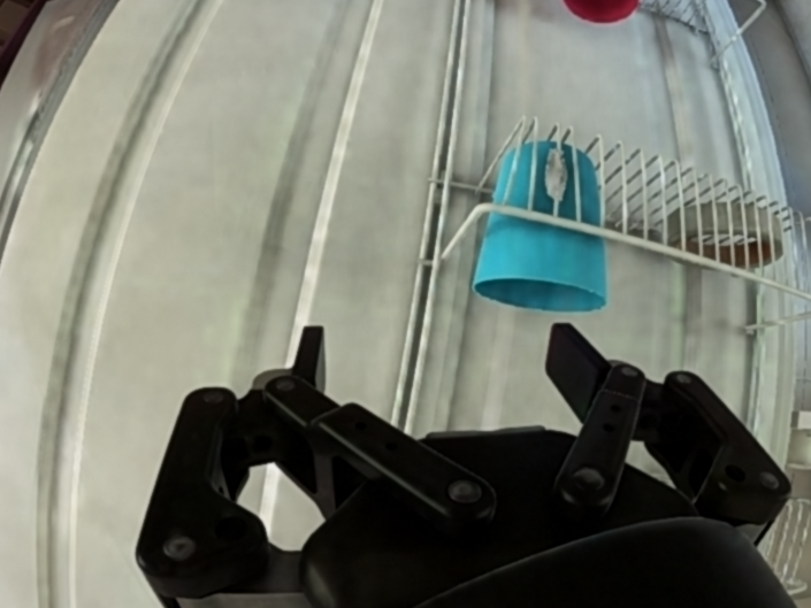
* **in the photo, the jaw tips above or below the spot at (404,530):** above
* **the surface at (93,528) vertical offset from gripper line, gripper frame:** down: 0.210 metres
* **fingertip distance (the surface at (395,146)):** 0.216 metres
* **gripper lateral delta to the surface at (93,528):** left: 0.257 metres
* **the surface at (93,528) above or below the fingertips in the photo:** below
